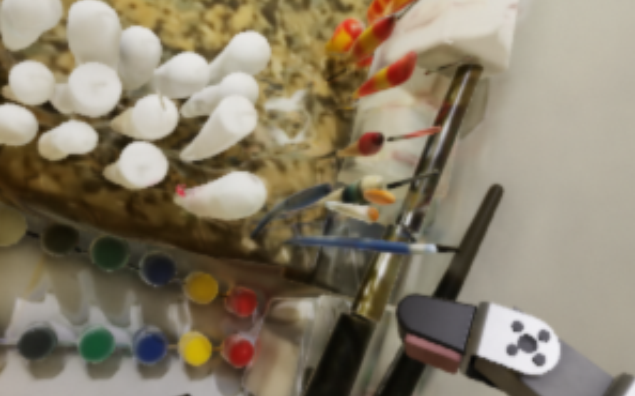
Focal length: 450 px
Say whether the paint pot strip at (54, 242) is located less than 100 millimetres from the camera that shot this. (Y/N)
N.

depth of the white foam float at (146, 43)
About 181 millimetres.

Point (345, 101) is less than 140 millimetres from camera, true? (Y/N)
N.

Is it the case that point (306, 93) lies farther from the camera than point (539, 343)? (Y/N)
Y.

Can you measure the white foam float at (146, 43) to the paint pot strip at (54, 242)?
About 133 millimetres.

